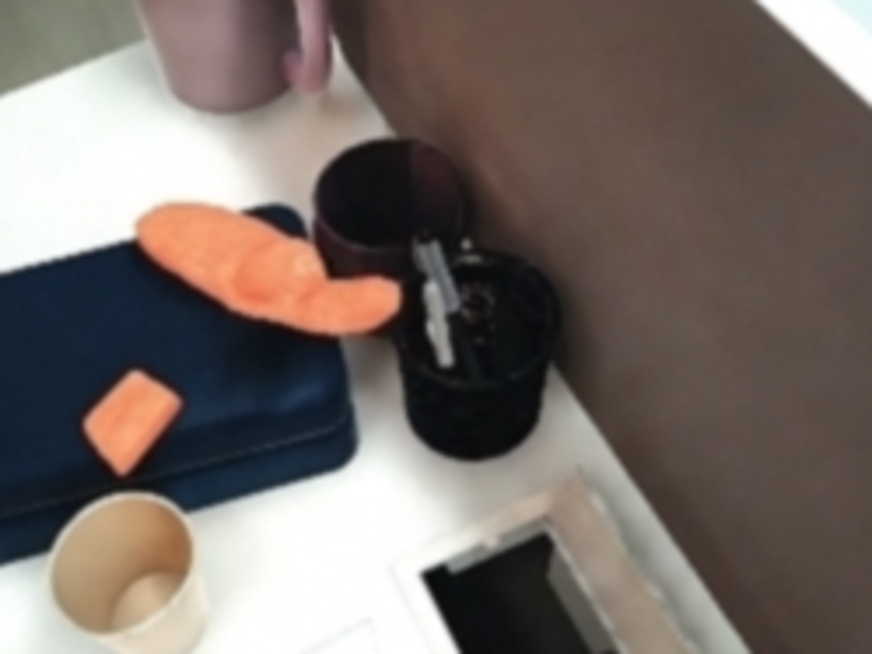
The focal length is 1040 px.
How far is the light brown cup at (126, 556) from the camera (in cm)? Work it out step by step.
Actual span: about 8.1 cm
Opposite edges: (126, 493), (126, 653)
Span in the image = 653 - 493 = 160 px
Depth = focal length * actual span / span in the image = 1040 * 8.1 / 160 = 52.6 cm
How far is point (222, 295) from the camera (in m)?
0.570
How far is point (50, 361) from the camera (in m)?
0.597
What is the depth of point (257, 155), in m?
0.777
